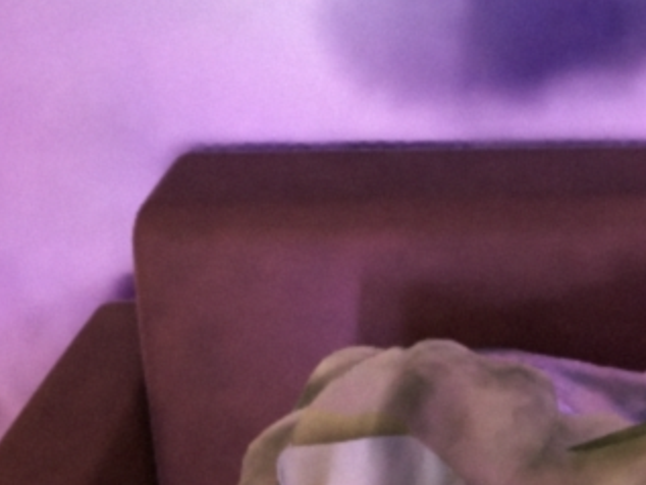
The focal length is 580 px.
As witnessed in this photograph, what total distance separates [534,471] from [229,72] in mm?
547

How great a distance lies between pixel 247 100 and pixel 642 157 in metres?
0.416

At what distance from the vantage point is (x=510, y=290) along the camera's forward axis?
505mm

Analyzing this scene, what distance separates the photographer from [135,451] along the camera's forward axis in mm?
595

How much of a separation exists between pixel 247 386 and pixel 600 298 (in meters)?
0.325

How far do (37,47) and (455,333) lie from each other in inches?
19.30

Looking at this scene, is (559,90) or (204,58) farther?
(204,58)

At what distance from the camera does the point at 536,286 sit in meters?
0.500

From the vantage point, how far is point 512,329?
1.678 feet

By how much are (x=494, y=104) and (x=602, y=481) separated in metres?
0.514

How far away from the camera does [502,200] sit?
50.7cm

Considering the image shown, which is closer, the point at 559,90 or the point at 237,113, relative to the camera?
the point at 559,90

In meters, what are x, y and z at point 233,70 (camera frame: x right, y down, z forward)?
(-0.088, -0.177, 0.598)

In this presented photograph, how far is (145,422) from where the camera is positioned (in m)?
0.612

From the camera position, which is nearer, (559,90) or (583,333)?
(583,333)

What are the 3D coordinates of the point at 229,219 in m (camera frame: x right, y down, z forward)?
(-0.078, -0.024, 0.542)

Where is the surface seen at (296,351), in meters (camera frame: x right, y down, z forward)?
(-0.018, 0.092, 0.549)

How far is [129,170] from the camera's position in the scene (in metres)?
0.688

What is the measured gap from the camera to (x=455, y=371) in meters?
0.134

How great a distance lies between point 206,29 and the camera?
57.7 cm

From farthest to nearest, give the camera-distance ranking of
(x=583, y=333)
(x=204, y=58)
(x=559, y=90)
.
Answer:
(x=204, y=58), (x=559, y=90), (x=583, y=333)

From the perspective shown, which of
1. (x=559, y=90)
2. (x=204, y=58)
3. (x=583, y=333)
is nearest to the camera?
(x=583, y=333)

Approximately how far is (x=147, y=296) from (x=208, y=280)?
0.057 m
